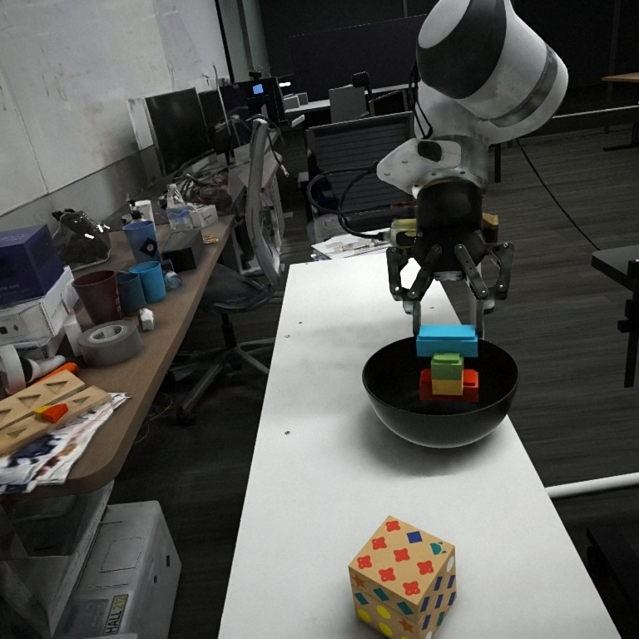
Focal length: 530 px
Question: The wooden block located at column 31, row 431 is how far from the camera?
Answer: 82.9 cm

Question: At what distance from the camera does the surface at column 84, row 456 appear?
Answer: 77.5 cm

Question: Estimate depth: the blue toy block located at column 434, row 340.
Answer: 56.6 cm

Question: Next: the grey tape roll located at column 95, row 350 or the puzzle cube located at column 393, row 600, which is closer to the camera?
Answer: The puzzle cube

